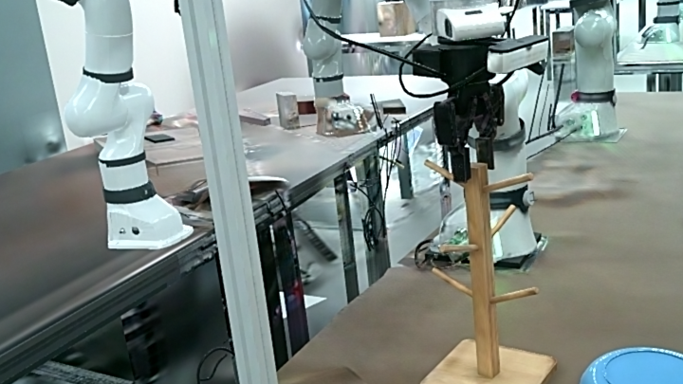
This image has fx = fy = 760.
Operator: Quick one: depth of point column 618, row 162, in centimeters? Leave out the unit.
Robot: 215.5
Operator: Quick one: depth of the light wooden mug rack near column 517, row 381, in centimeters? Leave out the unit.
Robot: 112.9
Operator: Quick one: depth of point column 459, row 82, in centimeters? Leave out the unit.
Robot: 99.6
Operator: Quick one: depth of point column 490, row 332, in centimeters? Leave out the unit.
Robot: 112.3
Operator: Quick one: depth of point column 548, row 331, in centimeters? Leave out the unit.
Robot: 128.7
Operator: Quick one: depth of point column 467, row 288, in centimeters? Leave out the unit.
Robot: 113.6
